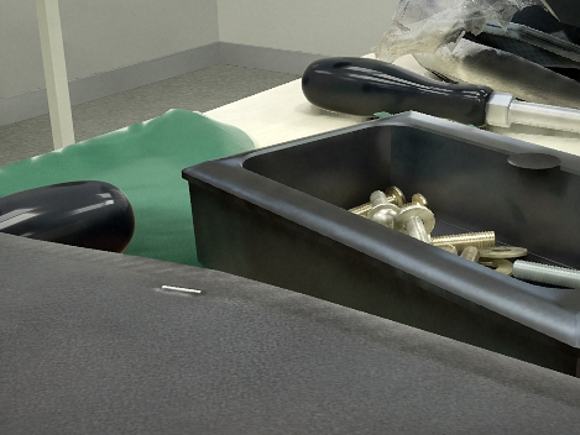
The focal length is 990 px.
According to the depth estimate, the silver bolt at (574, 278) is 30.9cm from the camera.
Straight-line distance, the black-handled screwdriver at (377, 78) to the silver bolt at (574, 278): 23.2cm.
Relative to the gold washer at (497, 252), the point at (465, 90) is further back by 17.2cm.
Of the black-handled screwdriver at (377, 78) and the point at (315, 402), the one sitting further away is the black-handled screwdriver at (377, 78).
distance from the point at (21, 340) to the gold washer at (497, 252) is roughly 18.4cm
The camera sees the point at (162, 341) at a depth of 18.8cm.
